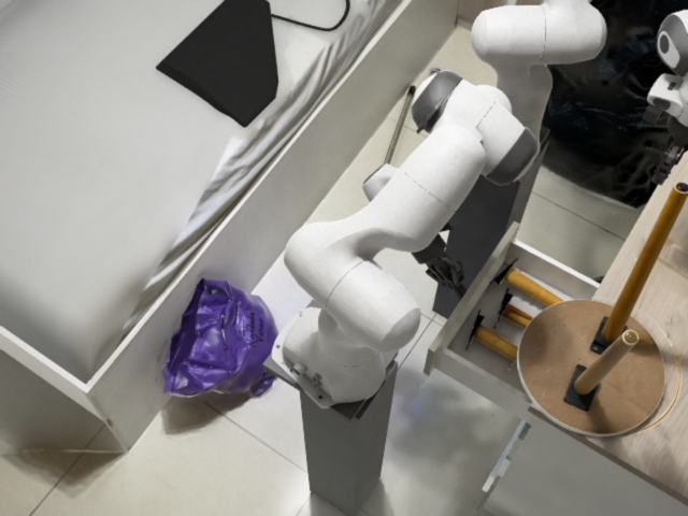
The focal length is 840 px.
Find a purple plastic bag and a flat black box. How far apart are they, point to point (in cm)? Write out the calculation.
Purple plastic bag: pixel (231, 326), depth ≈ 231.2 cm
Flat black box: pixel (248, 80), depth ≈ 225.0 cm
Offset in the image plane ≈ 66.7 cm
Depth offset = 231.2 - 225.0 = 6.2 cm
Distance = √(offset in the image plane² + depth offset²) = √(66.7² + 6.2²) = 67.0 cm
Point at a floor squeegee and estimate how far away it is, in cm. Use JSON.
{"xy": [413, 89], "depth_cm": 300.0}
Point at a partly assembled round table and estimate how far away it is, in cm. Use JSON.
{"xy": [615, 402], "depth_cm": 158.7}
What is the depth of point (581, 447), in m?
1.65
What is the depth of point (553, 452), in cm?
173.9
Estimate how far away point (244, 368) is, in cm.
230.4
